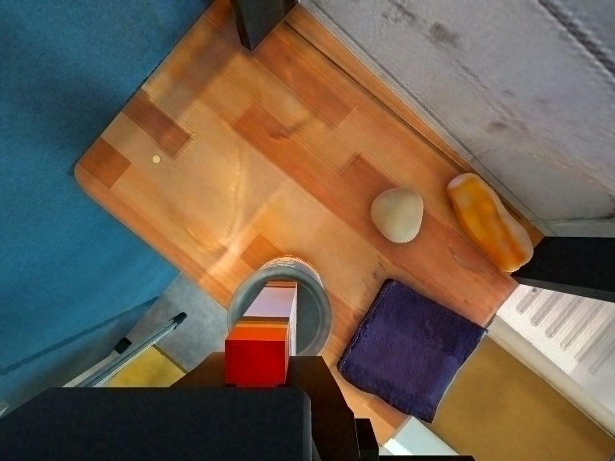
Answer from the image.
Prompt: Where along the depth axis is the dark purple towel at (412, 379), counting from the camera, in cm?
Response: roughly 23.0 cm

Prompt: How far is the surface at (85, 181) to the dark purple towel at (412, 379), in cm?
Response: roughly 35.7 cm

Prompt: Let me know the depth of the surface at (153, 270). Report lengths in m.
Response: roughly 0.578 m

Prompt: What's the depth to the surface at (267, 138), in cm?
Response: roughly 23.4 cm

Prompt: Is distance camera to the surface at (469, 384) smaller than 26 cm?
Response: no

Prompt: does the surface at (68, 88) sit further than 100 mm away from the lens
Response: yes

